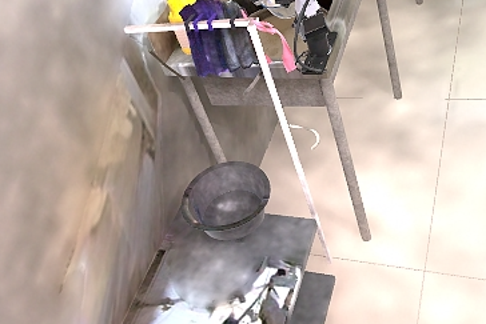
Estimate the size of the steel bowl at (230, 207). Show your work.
True size ≈ 27.6 cm
Opposite edges: (215, 238), (235, 161)
Size in the image = √((235 - 215)² + (238 - 161)²) = 80 px
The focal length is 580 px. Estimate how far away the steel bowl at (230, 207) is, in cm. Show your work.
Distance from the camera = focal length × true size / size in the image = 580 × 27.6 / 80 = 200.1 cm
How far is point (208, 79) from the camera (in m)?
2.050
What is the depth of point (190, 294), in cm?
183.9
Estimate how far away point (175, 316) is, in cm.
179.4
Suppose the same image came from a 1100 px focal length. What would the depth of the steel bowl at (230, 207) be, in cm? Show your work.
Distance from the camera = focal length × true size / size in the image = 1100 × 27.6 / 80 = 379.5 cm
